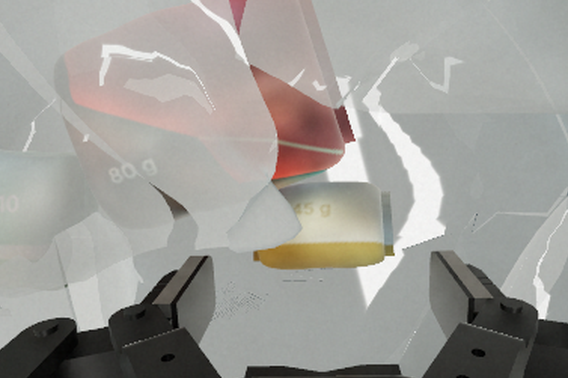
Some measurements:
1. In the image from the wrist camera, what shift lines the gripper up on the spot at <311, 226>? Use mm.
left by 4 mm / up by 15 mm
2. how far ahead along the gripper direction is the spot at <311, 226>
Use mm.
about 11 mm
3. For the spot at <312, 127>, what's the left/right correction for the gripper? Use mm.
left by 3 mm
4. Please find the distance between the spot at <303, 241> and the gripper's fingertips. Use mm.
about 15 mm
